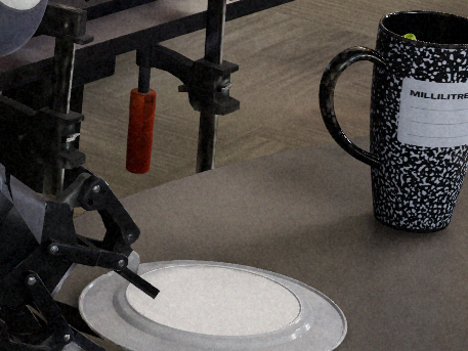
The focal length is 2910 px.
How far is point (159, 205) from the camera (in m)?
2.252
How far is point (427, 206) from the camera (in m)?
2.232
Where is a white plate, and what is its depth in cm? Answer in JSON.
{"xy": [232, 297], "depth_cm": 205.8}
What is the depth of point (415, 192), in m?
2.226
